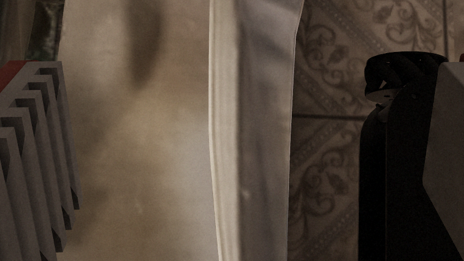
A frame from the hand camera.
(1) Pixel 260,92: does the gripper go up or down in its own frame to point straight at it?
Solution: down
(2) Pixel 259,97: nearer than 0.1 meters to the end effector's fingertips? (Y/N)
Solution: Y
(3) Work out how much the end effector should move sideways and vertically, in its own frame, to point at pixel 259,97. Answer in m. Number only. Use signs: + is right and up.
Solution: 0.004, -0.023
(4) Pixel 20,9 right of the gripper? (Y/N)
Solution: N
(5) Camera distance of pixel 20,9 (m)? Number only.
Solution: 0.226
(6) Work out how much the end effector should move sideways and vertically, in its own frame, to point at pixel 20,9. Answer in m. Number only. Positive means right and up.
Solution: -0.087, -0.032
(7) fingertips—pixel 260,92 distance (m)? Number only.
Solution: 0.061
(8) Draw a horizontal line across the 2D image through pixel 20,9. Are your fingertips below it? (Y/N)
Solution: Y
